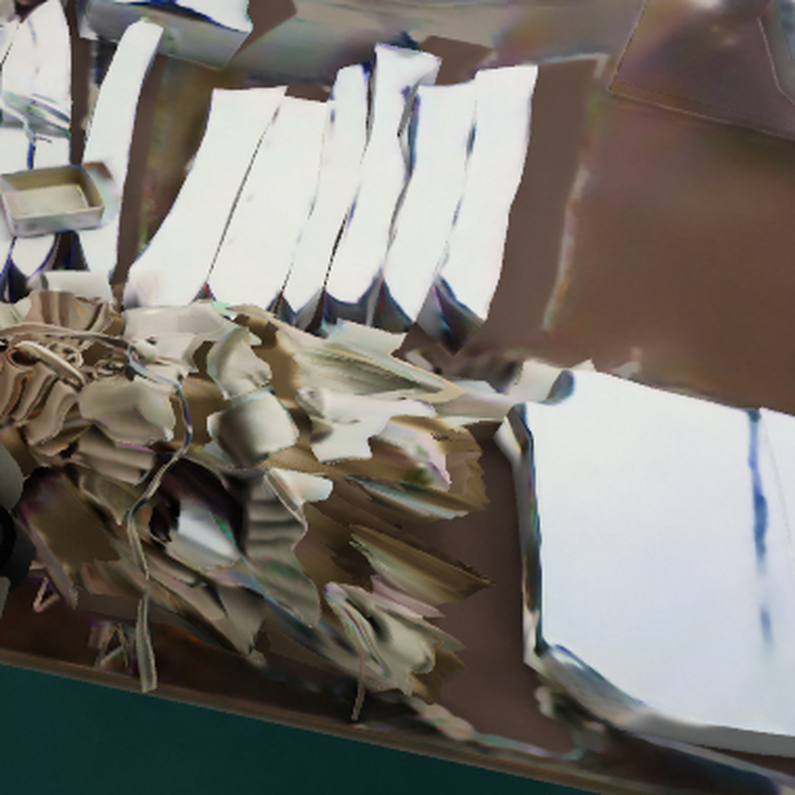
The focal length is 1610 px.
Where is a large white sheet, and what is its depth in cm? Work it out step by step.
Pixel: (624, 605)
Edge pixels: (607, 374), (687, 742)
Size in pixels = sqrt((687 - 607)^2 + (742 - 374)^2) = 377 px
Physical size: about 53.9 cm
Depth = focal length * physical size / size in pixels = 1610 * 53.9 / 377 = 230.2 cm
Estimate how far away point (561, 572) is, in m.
2.216
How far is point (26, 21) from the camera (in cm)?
262.5
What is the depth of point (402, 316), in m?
2.433
